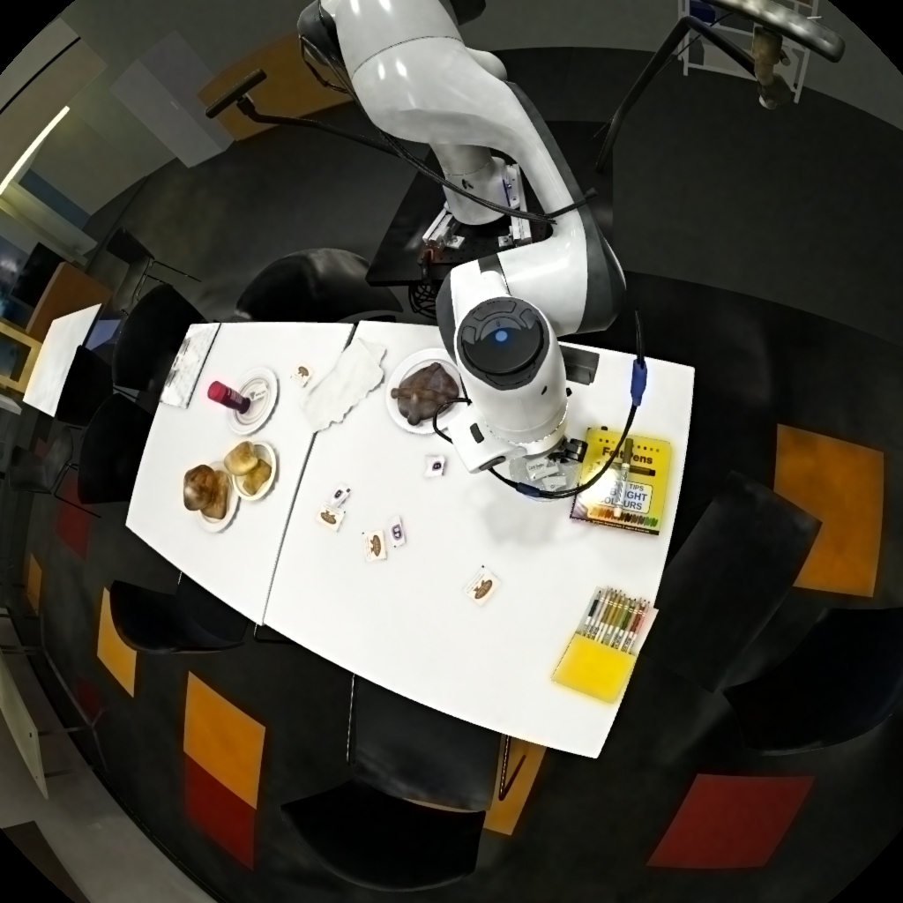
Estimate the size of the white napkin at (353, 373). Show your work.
Real size ≈ 23.8 cm
Opposite edges: (308, 419), (381, 346)
Size in the image = √((381 − 308)² + (419 − 346)²) = 103 px
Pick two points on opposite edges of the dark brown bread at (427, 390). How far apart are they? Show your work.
Real size ≈ 12.6 cm
Opposite edges: (399, 412), (449, 374)
Size in the image = √((449 − 399)² + (412 − 374)²) = 63 px
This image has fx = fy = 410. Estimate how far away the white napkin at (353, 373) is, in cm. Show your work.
Depth = focal length × real size / size in the image = 410 × 23.8 / 103 = 94.7 cm
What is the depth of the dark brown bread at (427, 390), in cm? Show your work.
Depth = focal length × real size / size in the image = 410 × 12.6 / 63 = 82.0 cm
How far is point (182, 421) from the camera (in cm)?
106.1
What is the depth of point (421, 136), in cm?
27.9
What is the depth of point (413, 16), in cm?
19.1
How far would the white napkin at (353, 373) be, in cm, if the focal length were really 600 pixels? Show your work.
Depth = focal length × real size / size in the image = 600 × 23.8 / 103 = 138.6 cm
